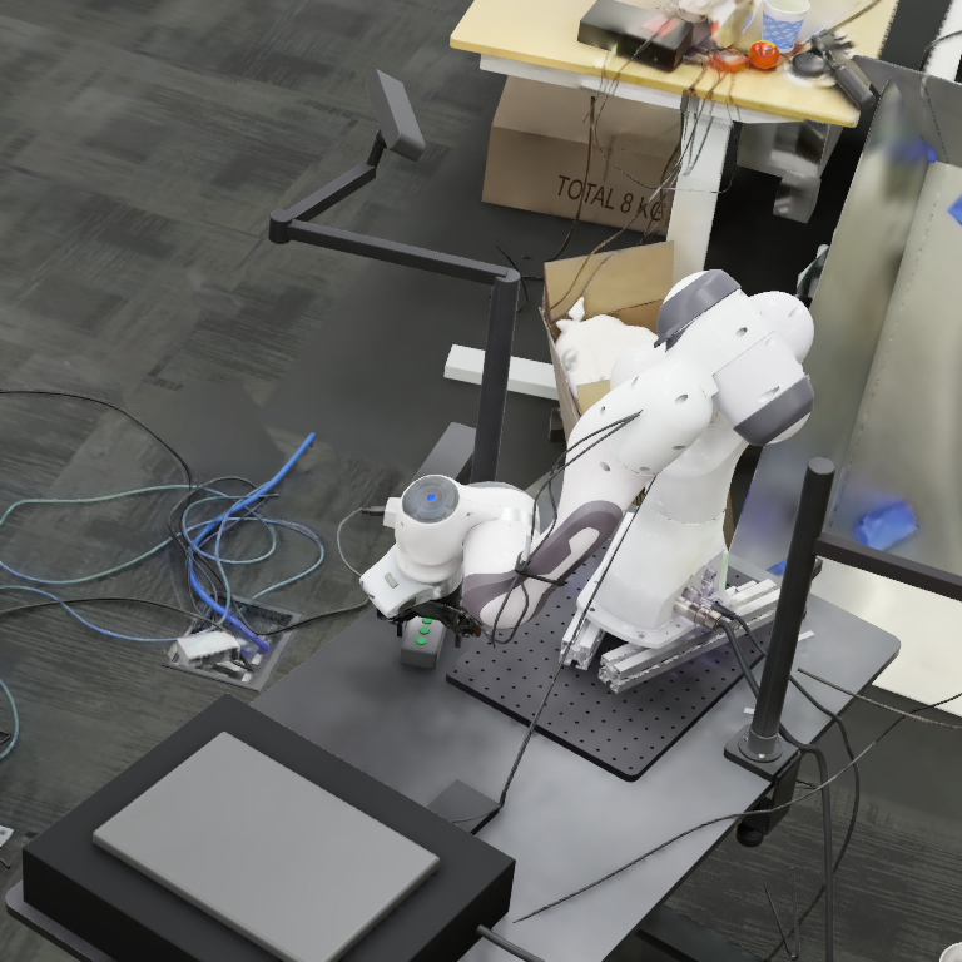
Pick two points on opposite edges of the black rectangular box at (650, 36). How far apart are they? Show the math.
True size ≈ 24.8 cm
Opposite edges: (582, 16), (708, 53)
Size in the image = √((708 - 582)² + (53 - 16)²) = 131 px
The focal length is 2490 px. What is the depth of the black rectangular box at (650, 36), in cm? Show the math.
Distance from the camera = focal length × true size / size in the image = 2490 × 24.8 / 131 = 471.4 cm
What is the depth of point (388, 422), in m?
4.967
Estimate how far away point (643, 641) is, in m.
3.298
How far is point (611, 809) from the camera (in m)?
3.141
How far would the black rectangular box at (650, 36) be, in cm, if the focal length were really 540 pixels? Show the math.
Distance from the camera = focal length × true size / size in the image = 540 × 24.8 / 131 = 102.2 cm
